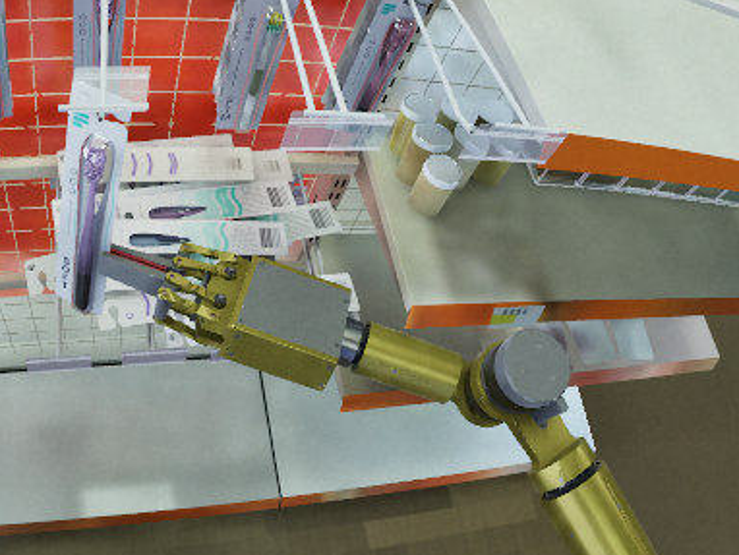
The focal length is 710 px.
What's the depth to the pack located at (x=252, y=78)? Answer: 0.73 m
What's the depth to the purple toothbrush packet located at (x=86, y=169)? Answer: 0.50 m
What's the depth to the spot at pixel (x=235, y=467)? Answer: 1.52 m
